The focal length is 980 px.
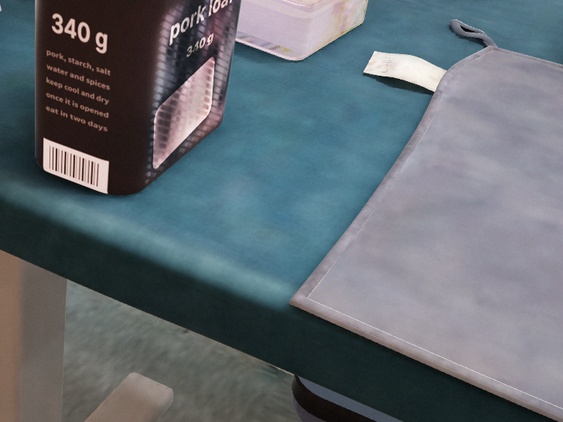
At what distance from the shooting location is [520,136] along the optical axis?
45.4cm

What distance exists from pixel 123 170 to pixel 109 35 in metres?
0.052

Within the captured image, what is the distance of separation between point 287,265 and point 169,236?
43mm

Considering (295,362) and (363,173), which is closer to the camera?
(295,362)

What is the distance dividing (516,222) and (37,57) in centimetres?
19.3

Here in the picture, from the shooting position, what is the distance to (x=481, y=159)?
0.429 m

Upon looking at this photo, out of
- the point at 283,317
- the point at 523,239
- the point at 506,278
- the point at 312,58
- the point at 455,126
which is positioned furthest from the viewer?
the point at 312,58

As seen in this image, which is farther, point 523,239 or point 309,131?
point 309,131

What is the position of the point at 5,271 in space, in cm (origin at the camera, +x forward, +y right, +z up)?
(84.8, -24.2, -5.3)

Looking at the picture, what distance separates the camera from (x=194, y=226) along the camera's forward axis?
1.162 feet

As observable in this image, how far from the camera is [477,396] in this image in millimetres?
306

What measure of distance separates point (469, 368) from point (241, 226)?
101 mm

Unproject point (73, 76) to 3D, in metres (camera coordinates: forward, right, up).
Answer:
(0.342, -0.073, 0.047)

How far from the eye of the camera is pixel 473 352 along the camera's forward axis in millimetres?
313

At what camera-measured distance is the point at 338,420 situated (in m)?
1.106

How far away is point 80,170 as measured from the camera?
1.185 ft

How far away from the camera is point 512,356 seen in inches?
12.42
